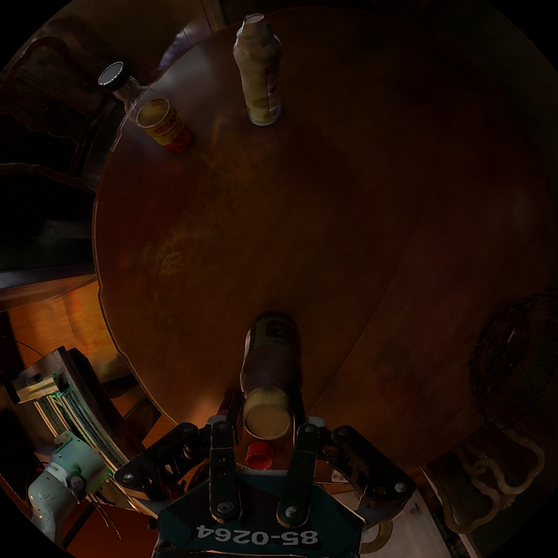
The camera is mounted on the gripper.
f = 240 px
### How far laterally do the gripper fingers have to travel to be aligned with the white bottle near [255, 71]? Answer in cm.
From here, 1.9cm left.

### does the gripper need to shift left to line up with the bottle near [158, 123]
yes

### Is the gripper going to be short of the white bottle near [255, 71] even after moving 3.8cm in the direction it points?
yes

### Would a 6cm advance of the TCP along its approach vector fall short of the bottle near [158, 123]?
yes

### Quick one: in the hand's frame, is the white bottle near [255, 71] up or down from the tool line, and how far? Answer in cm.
Target offset 32.2cm up.

